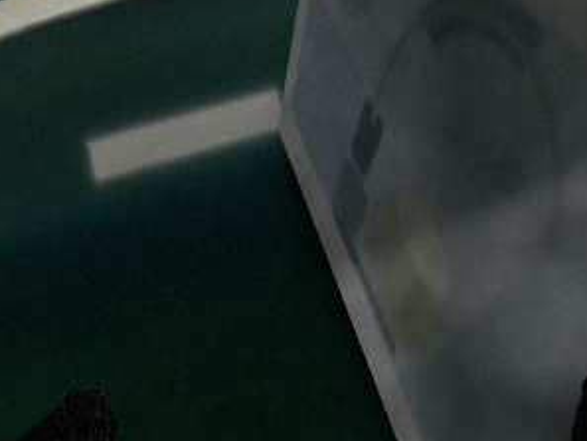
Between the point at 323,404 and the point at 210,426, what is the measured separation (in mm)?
47

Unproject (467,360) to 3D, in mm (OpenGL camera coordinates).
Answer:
(47, -38, -152)

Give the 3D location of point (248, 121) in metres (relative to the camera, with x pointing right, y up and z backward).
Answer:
(-0.024, 0.051, -0.303)

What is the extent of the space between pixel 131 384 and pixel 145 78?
0.563 ft

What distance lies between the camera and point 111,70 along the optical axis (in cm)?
32.3

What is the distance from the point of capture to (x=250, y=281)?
261 millimetres

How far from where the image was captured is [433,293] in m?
0.164

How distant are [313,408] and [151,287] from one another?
90 millimetres

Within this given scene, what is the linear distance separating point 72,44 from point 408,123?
0.258m

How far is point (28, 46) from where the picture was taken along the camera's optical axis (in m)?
0.336

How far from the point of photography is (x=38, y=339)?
24.8 centimetres

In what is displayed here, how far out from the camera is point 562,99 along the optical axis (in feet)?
0.322

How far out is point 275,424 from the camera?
0.758ft

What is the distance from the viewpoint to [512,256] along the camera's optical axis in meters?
0.124

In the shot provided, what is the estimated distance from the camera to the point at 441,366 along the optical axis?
0.168 metres

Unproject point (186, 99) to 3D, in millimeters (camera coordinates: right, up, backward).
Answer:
(-58, 65, -311)
